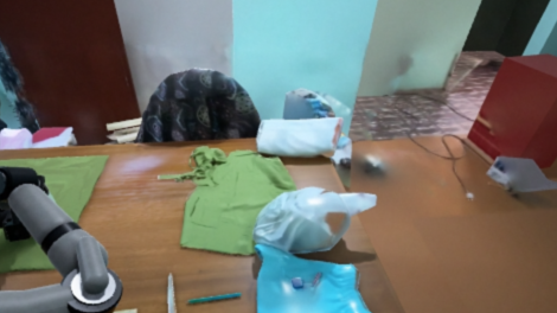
which is deeper the dark patterned furnishing located at (x=198, y=97) or the green fabric located at (x=217, y=218)
1. the dark patterned furnishing
2. the green fabric
Answer:
1. the dark patterned furnishing
Roughly how long would you say the white folded cloth located at (x=282, y=144) is?
1. 152 millimeters
2. 314 millimeters
Answer:
2. 314 millimeters
Which has the larger distance to the camera, the blue plastic bag located at (x=322, y=308) or the white folded cloth located at (x=282, y=144)?
1. the blue plastic bag
2. the white folded cloth
Answer:
2. the white folded cloth
